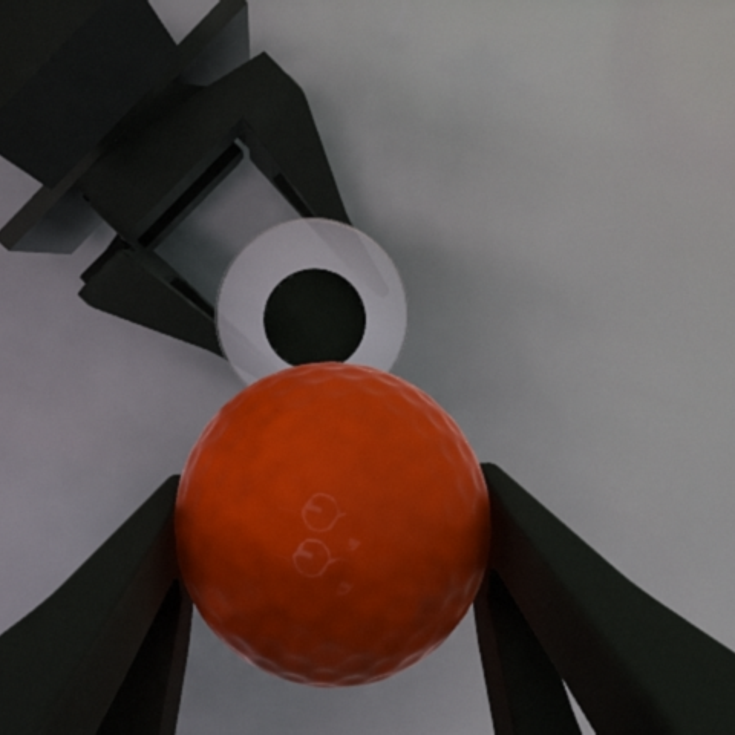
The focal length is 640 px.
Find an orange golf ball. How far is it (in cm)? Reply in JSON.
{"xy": [277, 532], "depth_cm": 7.0}
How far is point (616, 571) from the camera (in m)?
0.064
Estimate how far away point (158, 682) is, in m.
0.083
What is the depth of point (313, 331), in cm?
28.4
